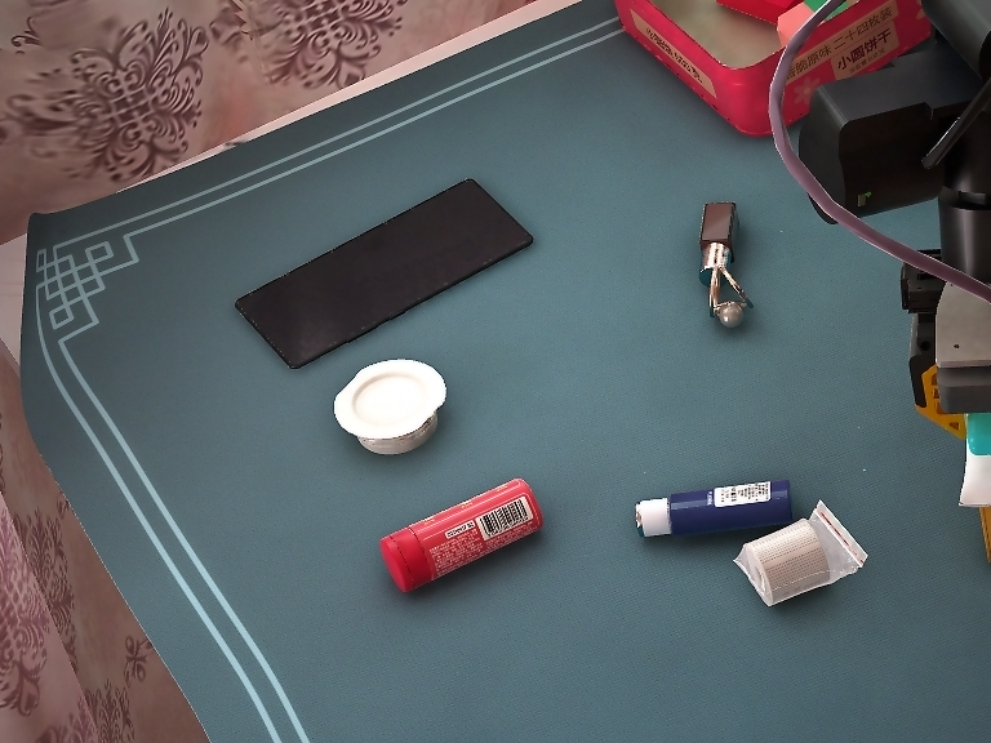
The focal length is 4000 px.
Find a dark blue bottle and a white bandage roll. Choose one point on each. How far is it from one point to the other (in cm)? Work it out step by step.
Dark blue bottle: at (741, 501), depth ≈ 228.0 cm
White bandage roll: at (795, 560), depth ≈ 222.5 cm
Difference across the image ≈ 4.1 cm
Depth difference = 228.0 - 222.5 = 5.5 cm
Straight-line distance = √(difference across the image² + depth difference²) = √(4.1² + 5.5²) = 6.9 cm
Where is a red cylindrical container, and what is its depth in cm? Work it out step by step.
Position in the image: (445, 541)
Opposite edges: (423, 552), (535, 499)
Size in the image = √((535 - 423)² + (552 - 499)²) = 124 px
True size ≈ 7.2 cm
Distance = focal length · true size / size in the image = 4000 · 7.2 / 124 = 232.3 cm
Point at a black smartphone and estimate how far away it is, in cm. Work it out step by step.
Position in the image: (396, 248)
Opposite edges: (261, 337), (505, 209)
Size in the image = √((505 - 261)² + (337 - 209)²) = 276 px
True size ≈ 17.8 cm
Distance = focal length · true size / size in the image = 4000 · 17.8 / 276 = 258.0 cm
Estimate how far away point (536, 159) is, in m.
2.572
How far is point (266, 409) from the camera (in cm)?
244.1
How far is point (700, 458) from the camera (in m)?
2.345
